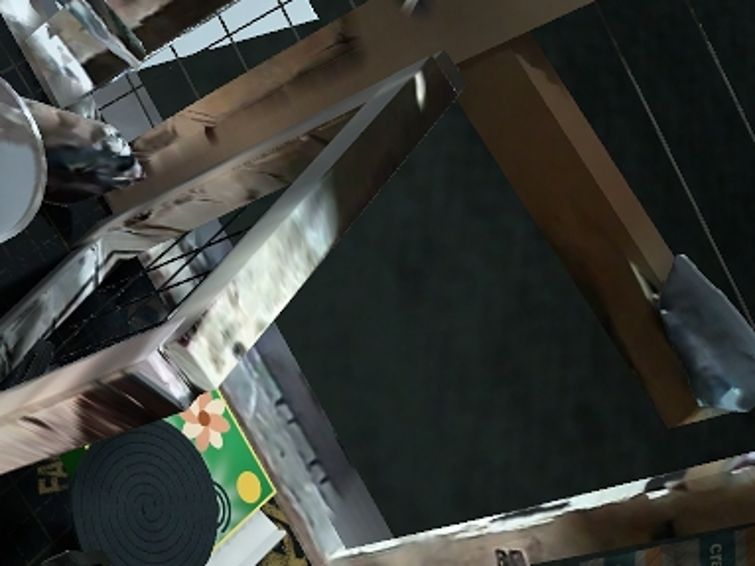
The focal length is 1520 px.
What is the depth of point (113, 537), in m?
1.046
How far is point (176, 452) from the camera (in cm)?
111.0
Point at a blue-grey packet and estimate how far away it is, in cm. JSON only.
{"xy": [710, 338], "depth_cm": 92.8}
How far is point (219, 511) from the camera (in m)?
1.128
